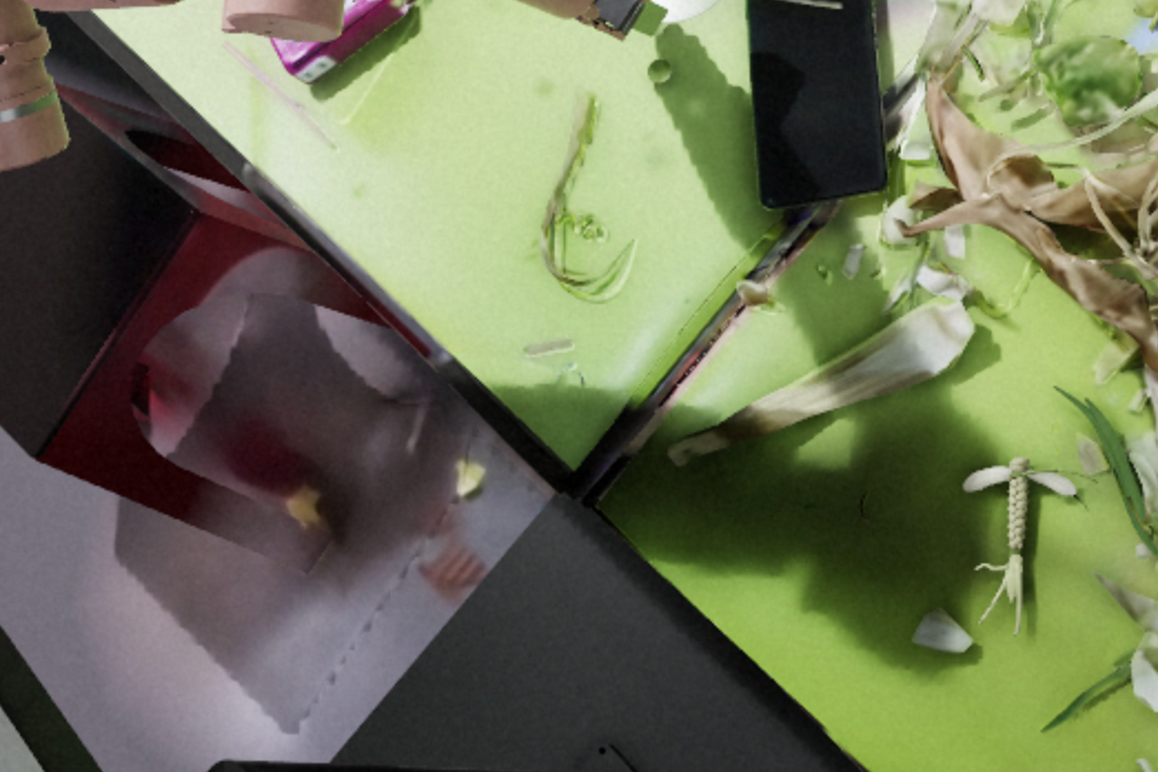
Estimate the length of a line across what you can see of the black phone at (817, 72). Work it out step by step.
Actual span ≈ 8.0 cm
Endpoints: (750, 78), (878, 67)
Span in the image = √((878 - 750)² + (78 - 67)²) = 128 px
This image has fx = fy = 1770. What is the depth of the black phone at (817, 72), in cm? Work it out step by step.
Distance = focal length × actual span / span in the image = 1770 × 8.0 / 128 = 110.6 cm
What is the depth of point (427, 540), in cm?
211.5
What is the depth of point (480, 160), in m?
1.205
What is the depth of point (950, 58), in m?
1.026
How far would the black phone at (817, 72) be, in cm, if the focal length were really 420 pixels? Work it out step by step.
Distance = focal length × actual span / span in the image = 420 × 8.0 / 128 = 26.2 cm
